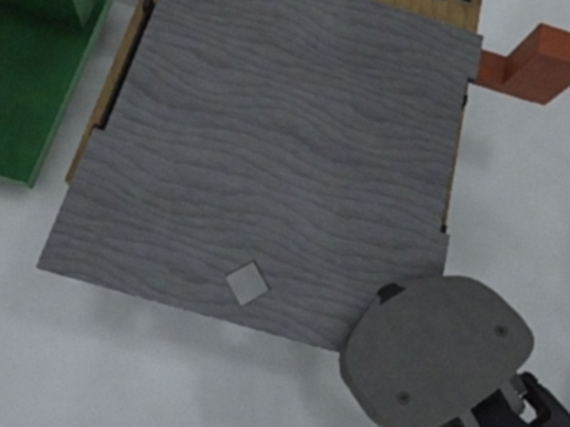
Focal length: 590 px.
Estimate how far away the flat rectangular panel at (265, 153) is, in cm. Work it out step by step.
Real size ~ 12.8 cm
Opposite edges: (115, 104), (443, 211)
Size in the image = sqrt((443 - 115)**2 + (211 - 104)**2) = 345 px
Distance from the camera = focal length * real size / size in the image = 590 * 12.8 / 345 = 21.9 cm
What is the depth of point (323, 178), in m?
0.218
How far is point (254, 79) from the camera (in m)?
0.226
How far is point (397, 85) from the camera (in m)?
0.236
